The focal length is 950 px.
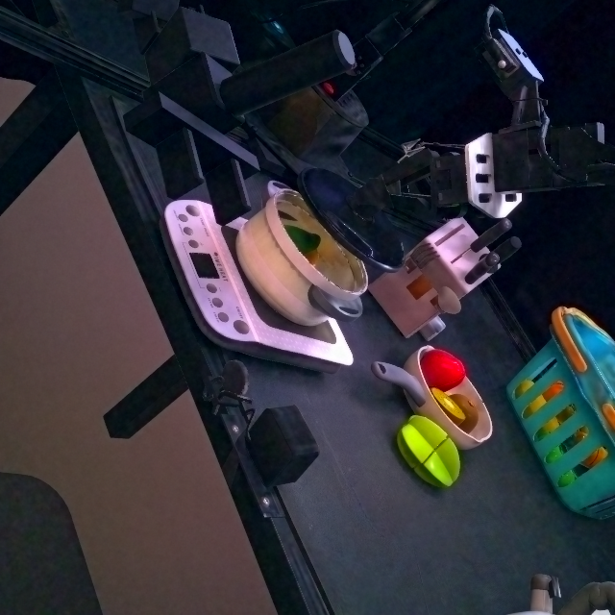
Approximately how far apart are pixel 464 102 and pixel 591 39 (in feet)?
0.694

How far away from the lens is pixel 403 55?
4.401 feet

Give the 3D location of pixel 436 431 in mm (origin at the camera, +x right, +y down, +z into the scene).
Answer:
(121, 117, 886)

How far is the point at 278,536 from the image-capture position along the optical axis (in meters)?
0.673

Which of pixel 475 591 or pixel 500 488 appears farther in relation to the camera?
pixel 500 488

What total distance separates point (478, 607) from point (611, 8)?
0.963m

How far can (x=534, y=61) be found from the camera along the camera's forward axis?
1.438 meters

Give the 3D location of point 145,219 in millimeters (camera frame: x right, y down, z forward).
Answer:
(-139, -75, 810)

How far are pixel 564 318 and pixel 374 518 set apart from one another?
1.601 feet

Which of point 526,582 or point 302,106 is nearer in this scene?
point 526,582

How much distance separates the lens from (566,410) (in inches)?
46.33

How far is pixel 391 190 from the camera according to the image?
80.6 centimetres

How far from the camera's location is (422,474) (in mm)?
889

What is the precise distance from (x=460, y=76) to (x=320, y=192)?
75.1cm

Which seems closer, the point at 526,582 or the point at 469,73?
the point at 526,582

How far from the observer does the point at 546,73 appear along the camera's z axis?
1.450 metres

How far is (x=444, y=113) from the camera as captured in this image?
4.971 feet
